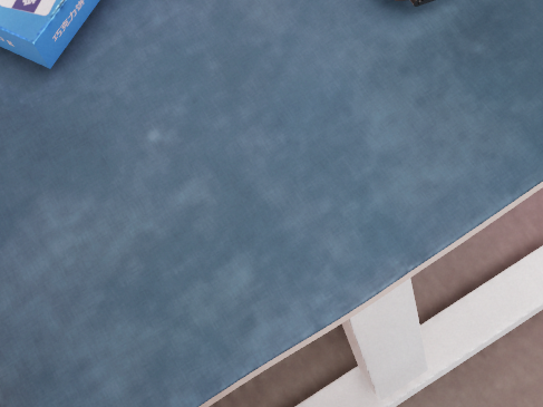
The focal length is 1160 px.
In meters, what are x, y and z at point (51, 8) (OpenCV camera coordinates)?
(-0.189, -0.168, 1.001)

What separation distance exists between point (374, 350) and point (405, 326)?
0.156 feet

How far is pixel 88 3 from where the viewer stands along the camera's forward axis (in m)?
1.03

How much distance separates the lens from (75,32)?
3.404 ft

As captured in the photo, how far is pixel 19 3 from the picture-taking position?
1.01 meters

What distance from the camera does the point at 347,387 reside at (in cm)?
159.1

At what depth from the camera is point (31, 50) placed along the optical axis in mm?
1009

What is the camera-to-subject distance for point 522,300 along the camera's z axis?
5.231 ft

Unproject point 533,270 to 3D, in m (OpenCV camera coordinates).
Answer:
(0.365, 0.094, 1.608)

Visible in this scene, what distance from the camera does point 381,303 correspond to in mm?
1263

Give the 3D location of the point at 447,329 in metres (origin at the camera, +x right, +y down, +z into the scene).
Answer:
(0.242, 0.173, 1.597)

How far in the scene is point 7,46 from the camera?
103.5 centimetres

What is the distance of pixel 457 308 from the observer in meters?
1.61
